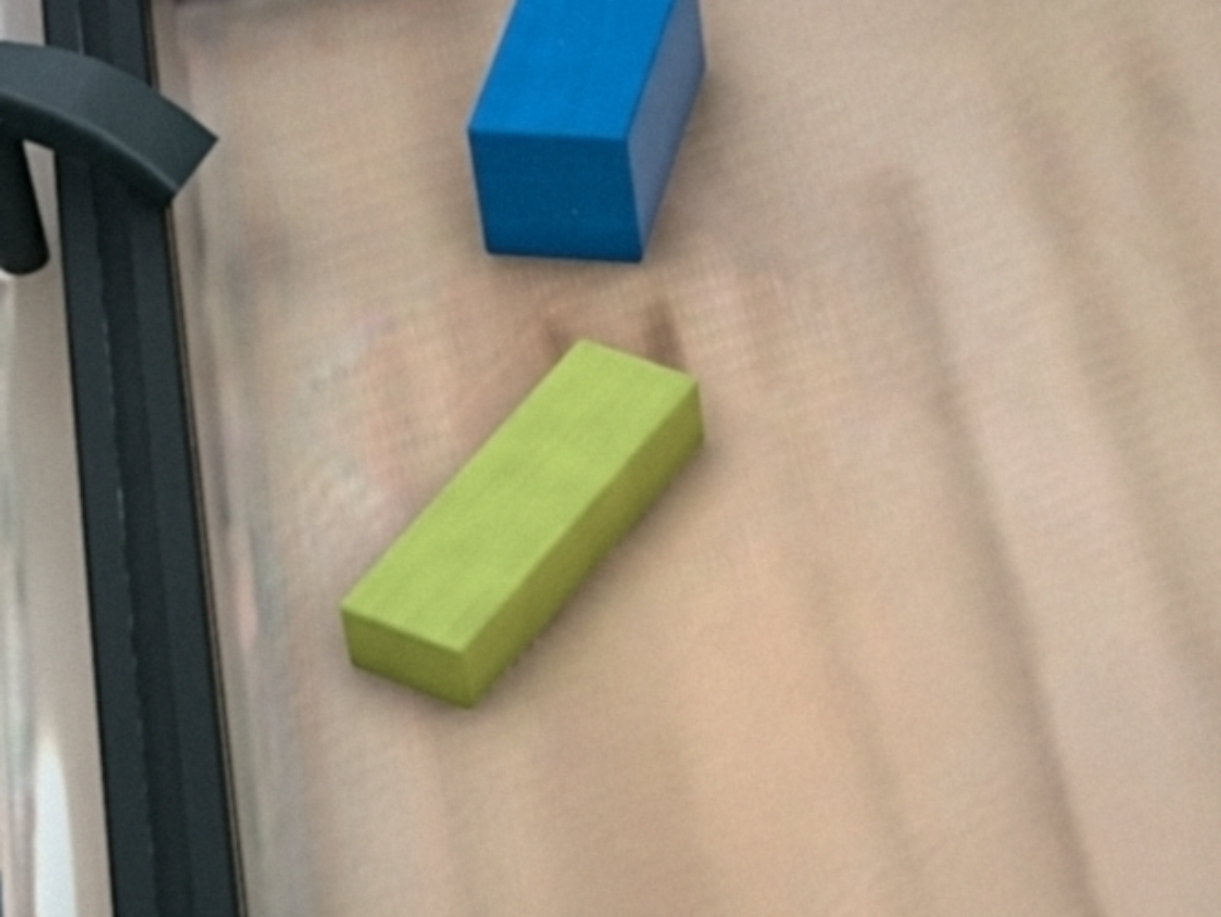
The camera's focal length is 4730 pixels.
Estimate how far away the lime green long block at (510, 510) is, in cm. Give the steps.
True size ≈ 2.8 cm
Endpoints: (462, 468), (586, 575)
Size in pixels = √((586 − 462)² + (575 − 468)²) = 164 px
Distance = focal length × true size ÷ size in pixels = 4730 × 2.8 ÷ 164 = 80.8 cm
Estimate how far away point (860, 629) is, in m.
0.795
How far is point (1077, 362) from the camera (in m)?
0.841
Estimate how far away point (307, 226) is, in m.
0.889
